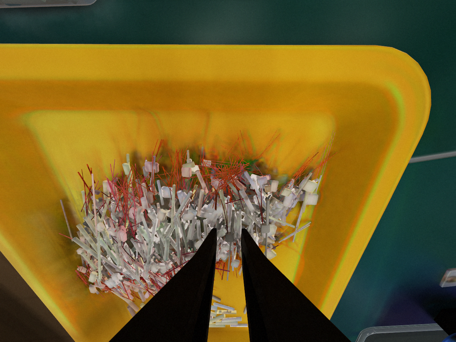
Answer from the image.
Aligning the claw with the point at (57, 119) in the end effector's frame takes 12 cm left and 8 cm up.
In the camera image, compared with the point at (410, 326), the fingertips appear higher.
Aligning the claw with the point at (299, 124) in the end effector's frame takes 5 cm right and 8 cm up.
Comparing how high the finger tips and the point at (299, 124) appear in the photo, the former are lower.
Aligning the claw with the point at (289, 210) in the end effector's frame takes 5 cm right and 1 cm up.
